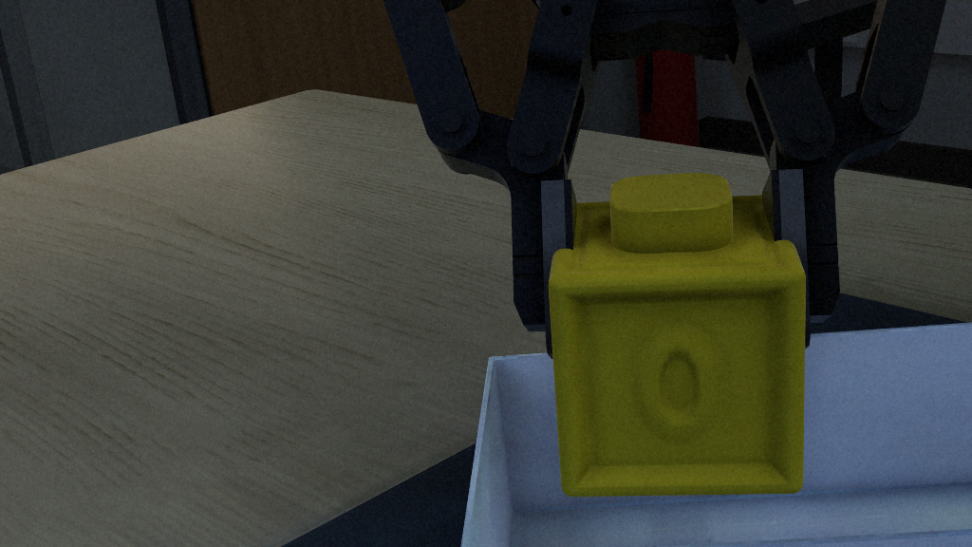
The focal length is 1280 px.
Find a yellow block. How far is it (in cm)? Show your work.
Pixel: (685, 308)
Edge pixels: (675, 173), (680, 495)
Apparent size = √((680 - 675)² + (495 - 173)²) = 322 px
Physical size ≈ 7.0 cm
Distance from the camera = focal length × physical size / apparent size = 1280 × 7.0 / 322 = 27.8 cm
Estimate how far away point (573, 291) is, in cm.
26.0
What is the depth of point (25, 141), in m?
1.60
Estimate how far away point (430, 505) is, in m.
0.36
